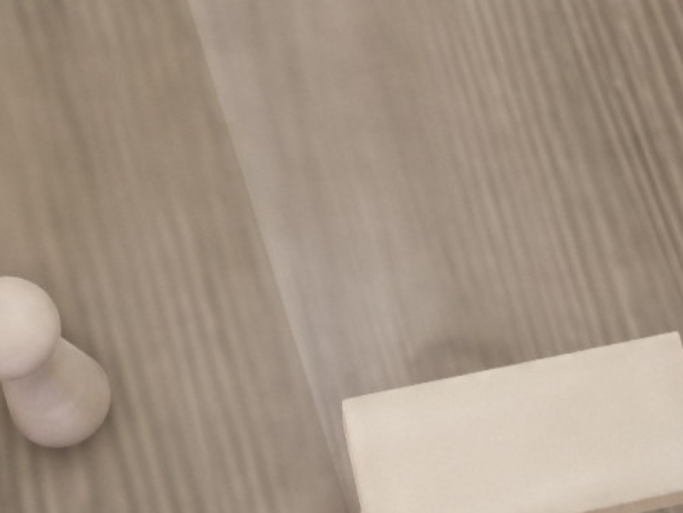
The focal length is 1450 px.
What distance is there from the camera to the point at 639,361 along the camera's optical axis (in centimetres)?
25.5

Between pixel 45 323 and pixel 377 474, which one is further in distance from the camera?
pixel 45 323

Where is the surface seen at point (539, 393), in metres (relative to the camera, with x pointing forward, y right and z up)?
(0.253, 0.035, -0.024)

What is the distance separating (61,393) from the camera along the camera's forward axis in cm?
31.3

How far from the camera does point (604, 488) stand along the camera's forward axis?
24.6cm

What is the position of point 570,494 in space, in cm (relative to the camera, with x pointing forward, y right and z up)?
(24.6, 3.9, -4.1)

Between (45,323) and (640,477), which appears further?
(45,323)

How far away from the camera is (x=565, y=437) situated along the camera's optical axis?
0.250 meters

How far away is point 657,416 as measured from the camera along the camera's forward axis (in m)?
0.251

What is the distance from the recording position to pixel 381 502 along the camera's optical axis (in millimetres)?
246

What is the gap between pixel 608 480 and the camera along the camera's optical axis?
0.810 ft

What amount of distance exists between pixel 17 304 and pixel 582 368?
11.0 cm

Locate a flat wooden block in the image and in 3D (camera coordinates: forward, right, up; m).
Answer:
[639,416], at (0.251, 0.052, -0.028)

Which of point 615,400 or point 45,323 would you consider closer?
point 615,400

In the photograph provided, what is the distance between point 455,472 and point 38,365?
0.090m

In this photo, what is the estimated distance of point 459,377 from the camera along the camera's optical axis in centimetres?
25.4
